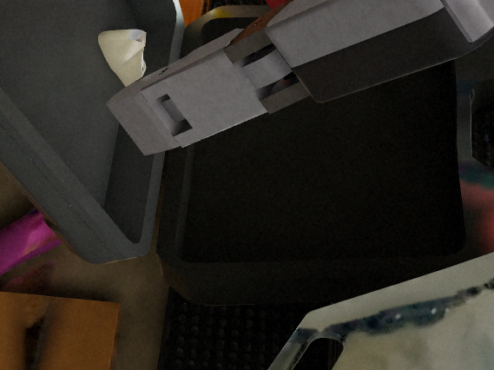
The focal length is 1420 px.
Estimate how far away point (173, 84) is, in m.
0.686
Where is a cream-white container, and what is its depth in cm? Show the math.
Pixel: (122, 45)
Edge pixels: (105, 58), (143, 58)
Apparent span = 143 - 105 = 38 px
True span ≈ 2.9 cm
Distance = focal length * true span / apparent span = 1420 * 2.9 / 38 = 108.4 cm
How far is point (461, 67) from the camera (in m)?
1.022
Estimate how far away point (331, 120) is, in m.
1.054
